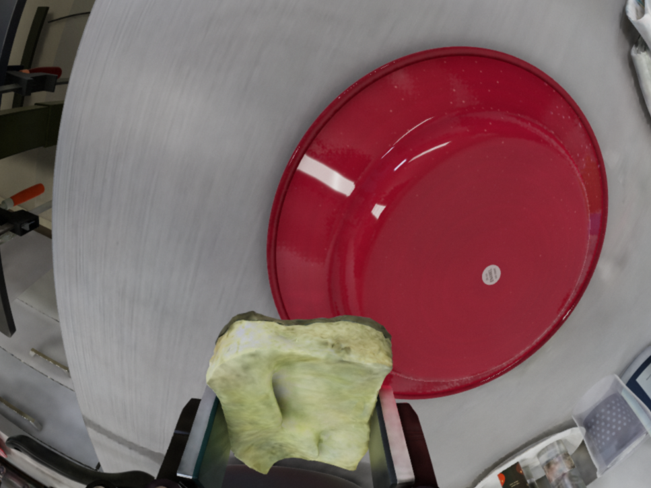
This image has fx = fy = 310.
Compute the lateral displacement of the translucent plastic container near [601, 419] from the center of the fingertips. Just about 36.8 centimetres right.
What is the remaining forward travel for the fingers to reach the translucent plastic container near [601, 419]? Approximately 5.1 centimetres.
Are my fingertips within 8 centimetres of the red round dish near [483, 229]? no
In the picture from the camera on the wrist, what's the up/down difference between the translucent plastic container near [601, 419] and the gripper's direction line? Go 19.3 centimetres down.
